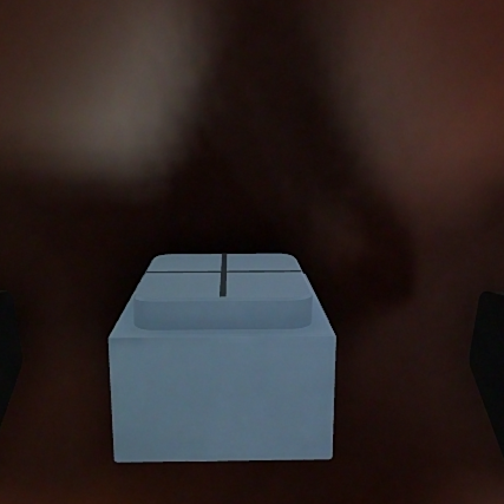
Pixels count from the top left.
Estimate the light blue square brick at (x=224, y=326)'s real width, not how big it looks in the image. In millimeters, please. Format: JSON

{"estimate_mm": 32}

